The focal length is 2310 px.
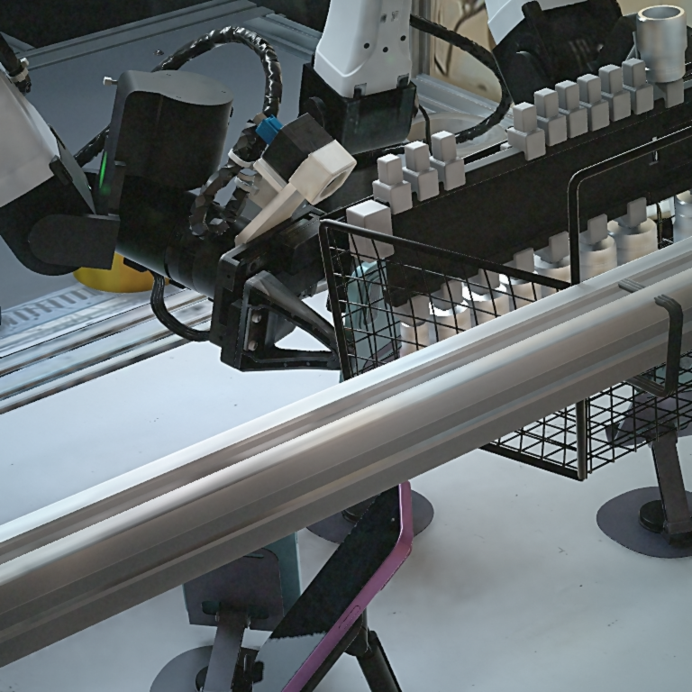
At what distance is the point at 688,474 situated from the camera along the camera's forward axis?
156.5cm

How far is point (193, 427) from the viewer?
5.324ft

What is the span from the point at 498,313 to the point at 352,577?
232mm

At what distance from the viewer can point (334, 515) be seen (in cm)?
151.5

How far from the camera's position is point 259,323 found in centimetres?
143.2

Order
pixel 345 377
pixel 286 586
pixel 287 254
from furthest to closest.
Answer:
pixel 287 254 → pixel 286 586 → pixel 345 377

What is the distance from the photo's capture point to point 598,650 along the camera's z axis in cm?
138.3

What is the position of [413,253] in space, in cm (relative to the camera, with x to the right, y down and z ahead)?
(2.9, -4.0, 100.4)

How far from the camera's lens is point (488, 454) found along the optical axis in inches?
62.56

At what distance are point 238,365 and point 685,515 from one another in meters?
0.304

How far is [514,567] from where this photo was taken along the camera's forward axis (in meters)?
1.464

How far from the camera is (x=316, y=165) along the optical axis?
4.602ft

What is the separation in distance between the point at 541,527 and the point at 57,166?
0.390 m

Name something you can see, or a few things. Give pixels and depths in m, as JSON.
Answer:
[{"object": "black wire basket", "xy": [340, 333], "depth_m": 1.008}, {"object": "black phone stand", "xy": [365, 645], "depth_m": 1.210}]

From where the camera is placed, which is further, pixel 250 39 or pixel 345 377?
pixel 250 39

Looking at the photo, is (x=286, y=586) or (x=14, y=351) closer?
(x=286, y=586)

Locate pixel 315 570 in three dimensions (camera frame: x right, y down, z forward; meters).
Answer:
(-0.019, 0.142, 1.460)

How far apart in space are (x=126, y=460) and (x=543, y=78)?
0.383 m
